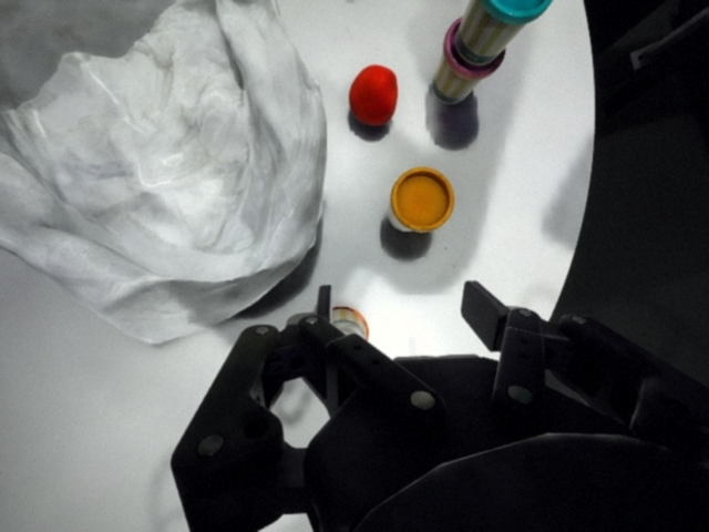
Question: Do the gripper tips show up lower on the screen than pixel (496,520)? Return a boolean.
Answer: false

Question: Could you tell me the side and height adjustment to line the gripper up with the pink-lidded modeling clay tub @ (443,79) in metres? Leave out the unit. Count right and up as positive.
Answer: +0.063, +0.139

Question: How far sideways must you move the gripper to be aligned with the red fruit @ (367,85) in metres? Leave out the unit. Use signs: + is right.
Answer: -0.007

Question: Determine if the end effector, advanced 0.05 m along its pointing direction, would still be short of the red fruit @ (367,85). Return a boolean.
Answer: true

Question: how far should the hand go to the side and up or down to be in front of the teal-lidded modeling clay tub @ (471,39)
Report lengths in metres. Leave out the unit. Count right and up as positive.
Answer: +0.066, +0.155

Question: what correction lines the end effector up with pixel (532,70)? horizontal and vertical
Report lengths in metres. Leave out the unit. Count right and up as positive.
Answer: +0.166, +0.157

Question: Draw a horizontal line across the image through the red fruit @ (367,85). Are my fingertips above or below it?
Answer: below

